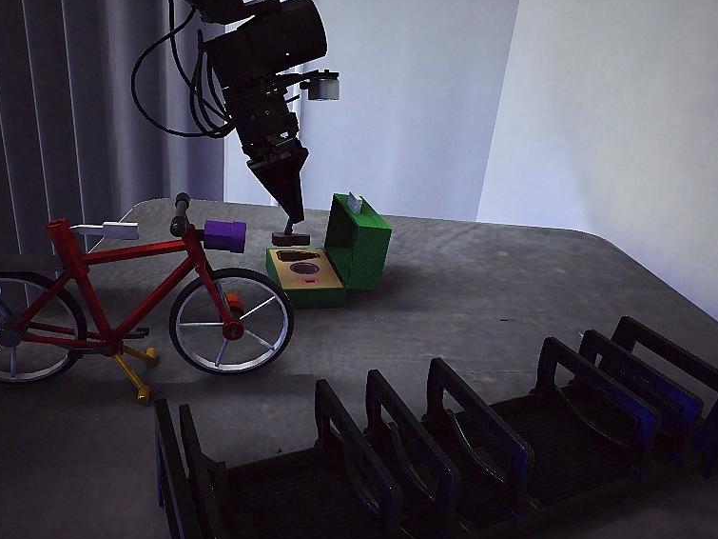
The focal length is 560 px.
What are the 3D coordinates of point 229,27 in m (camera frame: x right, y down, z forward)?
(-0.326, -0.611, 1.407)

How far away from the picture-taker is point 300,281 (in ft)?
1.998

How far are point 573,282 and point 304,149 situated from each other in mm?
413

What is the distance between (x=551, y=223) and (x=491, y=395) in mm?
766

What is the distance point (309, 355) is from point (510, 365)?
195 millimetres

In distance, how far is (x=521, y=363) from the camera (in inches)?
21.54

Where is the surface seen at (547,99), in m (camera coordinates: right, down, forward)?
(0.415, -0.374, 1.229)

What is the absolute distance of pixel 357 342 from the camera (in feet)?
1.808

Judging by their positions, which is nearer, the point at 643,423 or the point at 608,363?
the point at 643,423

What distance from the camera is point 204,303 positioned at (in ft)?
1.940

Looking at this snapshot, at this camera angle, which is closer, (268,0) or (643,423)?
(643,423)

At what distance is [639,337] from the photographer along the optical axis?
472mm

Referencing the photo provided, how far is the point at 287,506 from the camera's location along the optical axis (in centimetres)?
34.9

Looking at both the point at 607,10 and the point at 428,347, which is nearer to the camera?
the point at 428,347

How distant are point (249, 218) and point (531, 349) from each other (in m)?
0.470

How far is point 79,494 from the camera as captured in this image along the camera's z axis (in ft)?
1.144

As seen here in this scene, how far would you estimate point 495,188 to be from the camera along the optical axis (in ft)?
4.980
